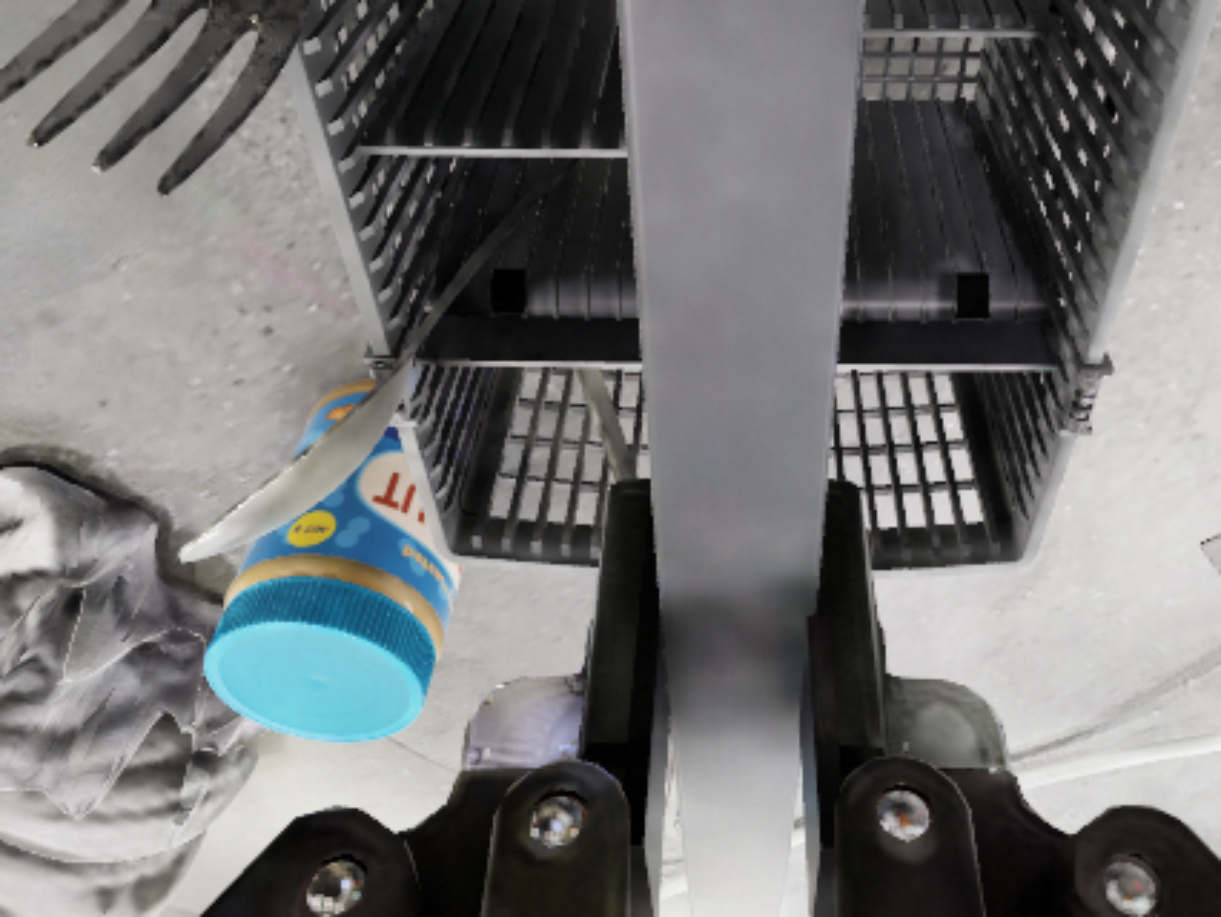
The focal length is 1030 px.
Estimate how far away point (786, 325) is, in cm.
8.3
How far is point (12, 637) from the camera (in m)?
0.426
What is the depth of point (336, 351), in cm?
40.5
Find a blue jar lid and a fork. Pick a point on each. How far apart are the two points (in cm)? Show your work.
Blue jar lid: at (313, 637), depth ≈ 32.9 cm
Fork: at (250, 15), depth ≈ 14.1 cm
Offset in the image plane ≈ 13.7 cm
Depth offset = 32.9 − 14.1 = 18.8 cm
Straight-line distance = √(offset in the image plane² + depth offset²) = √(13.7² + 18.8²) = 23.3 cm
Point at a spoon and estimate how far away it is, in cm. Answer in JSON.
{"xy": [250, 520], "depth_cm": 17.2}
